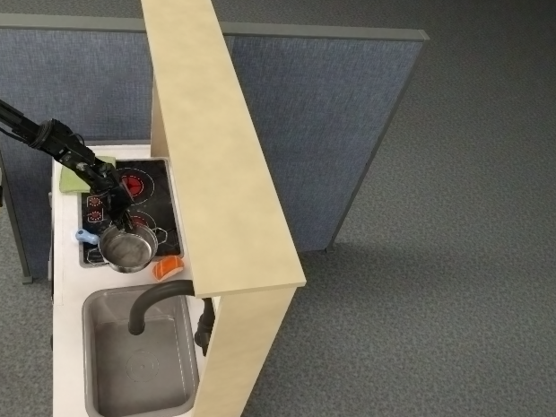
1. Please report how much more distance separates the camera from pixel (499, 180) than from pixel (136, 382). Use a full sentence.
Pixel (499, 180) is more remote from the camera than pixel (136, 382) by 59.2in.
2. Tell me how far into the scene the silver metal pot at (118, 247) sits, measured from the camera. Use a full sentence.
From where the picture was taken, the silver metal pot at (118, 247) is about 37.3in away.
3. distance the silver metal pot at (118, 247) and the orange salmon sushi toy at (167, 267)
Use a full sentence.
Measured point to point, the silver metal pot at (118, 247) and the orange salmon sushi toy at (167, 267) are 3.9in apart.
